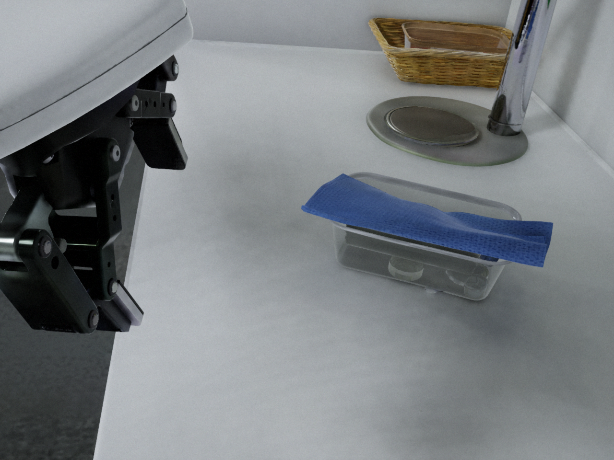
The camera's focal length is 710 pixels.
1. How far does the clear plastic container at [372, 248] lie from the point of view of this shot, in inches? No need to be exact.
25 in
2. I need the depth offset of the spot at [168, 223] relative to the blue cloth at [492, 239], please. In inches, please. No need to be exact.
6 in
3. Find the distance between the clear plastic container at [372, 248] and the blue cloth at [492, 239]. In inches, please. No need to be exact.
5 in
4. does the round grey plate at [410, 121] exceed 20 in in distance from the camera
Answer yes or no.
yes
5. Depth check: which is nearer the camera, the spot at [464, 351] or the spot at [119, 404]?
the spot at [119, 404]
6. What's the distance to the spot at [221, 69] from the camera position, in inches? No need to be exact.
43 in
